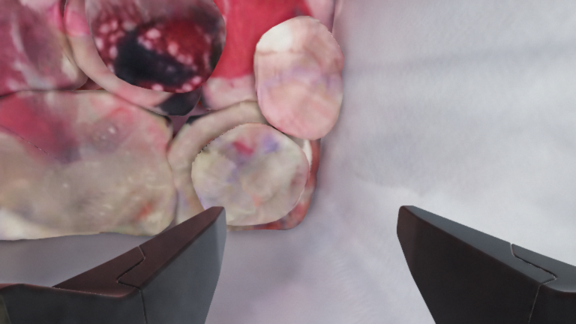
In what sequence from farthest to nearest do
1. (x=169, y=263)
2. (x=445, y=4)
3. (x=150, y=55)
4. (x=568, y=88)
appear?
(x=150, y=55)
(x=445, y=4)
(x=568, y=88)
(x=169, y=263)

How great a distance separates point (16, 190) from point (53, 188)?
0.100 ft

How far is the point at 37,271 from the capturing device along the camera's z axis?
26.3cm

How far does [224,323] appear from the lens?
22.7 centimetres

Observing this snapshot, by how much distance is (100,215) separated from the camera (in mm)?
332

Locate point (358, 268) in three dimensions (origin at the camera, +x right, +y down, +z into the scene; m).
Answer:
(0.060, 0.091, 0.278)

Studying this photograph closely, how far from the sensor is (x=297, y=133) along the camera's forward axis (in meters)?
0.34

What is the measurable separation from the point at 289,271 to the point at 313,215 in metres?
0.10

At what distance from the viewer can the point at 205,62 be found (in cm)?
29.6

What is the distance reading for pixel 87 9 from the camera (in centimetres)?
26.4

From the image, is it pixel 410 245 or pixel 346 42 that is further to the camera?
pixel 346 42

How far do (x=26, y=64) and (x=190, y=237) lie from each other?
12.19 inches

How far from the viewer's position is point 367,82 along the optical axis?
0.950 feet

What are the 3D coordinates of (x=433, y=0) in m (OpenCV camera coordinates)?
(0.095, -0.106, 0.212)

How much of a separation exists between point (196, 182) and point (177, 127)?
10.1 cm

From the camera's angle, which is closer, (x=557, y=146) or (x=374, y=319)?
(x=557, y=146)

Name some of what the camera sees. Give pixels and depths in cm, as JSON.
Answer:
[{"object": "pink cloth", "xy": [295, 66], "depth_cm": 32.2}, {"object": "beige cloth", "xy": [253, 195], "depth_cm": 33.5}]

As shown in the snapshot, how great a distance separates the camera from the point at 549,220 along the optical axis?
144 mm
